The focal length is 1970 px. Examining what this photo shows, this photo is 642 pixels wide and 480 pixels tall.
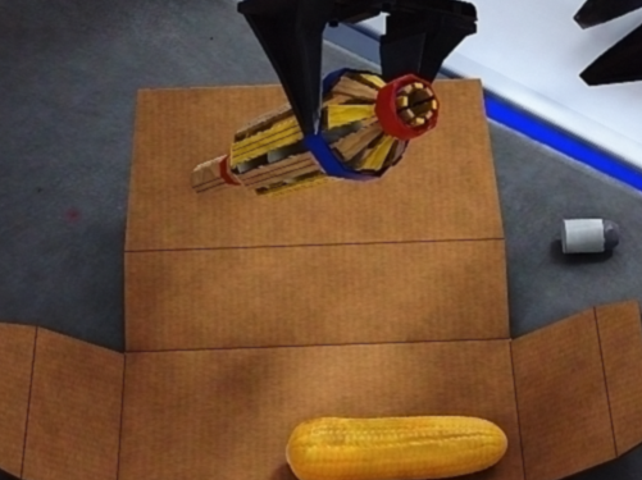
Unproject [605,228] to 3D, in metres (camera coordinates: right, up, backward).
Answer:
(0.192, 0.008, -1.326)

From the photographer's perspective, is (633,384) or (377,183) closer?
(633,384)

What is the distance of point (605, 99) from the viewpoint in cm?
144.6

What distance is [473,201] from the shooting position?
1.31 m

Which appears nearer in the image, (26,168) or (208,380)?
(208,380)

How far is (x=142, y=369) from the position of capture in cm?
127.6

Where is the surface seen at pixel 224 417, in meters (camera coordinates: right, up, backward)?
(-0.061, -0.112, -1.246)

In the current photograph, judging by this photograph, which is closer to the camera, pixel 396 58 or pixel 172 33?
pixel 396 58

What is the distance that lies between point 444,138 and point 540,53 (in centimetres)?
19.8

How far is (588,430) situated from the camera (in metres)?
1.20

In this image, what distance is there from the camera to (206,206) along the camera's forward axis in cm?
131.0

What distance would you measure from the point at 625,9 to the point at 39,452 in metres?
0.44

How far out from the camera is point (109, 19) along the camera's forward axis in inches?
60.11

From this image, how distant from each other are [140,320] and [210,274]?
0.180 feet

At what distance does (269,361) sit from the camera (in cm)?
127.7

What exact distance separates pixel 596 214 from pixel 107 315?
344mm

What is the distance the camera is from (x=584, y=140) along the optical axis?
4.678ft
